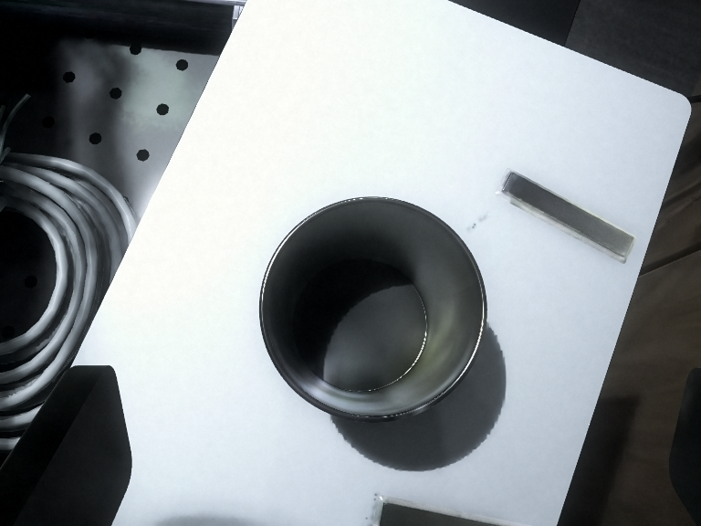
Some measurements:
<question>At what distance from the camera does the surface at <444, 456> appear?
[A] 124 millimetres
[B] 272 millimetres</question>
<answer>[B] 272 millimetres</answer>
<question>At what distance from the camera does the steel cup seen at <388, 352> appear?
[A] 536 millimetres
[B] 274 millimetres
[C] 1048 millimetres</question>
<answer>[B] 274 millimetres</answer>
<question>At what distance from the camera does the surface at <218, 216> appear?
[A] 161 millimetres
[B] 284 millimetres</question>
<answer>[B] 284 millimetres</answer>
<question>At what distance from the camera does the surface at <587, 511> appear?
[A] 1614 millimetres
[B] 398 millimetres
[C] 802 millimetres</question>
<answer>[C] 802 millimetres</answer>
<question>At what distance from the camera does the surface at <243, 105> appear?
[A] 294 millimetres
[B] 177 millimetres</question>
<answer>[A] 294 millimetres</answer>
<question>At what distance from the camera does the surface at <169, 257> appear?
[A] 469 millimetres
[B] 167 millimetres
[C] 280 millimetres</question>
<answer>[C] 280 millimetres</answer>
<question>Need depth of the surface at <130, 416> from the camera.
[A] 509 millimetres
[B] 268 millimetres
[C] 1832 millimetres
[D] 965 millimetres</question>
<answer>[B] 268 millimetres</answer>
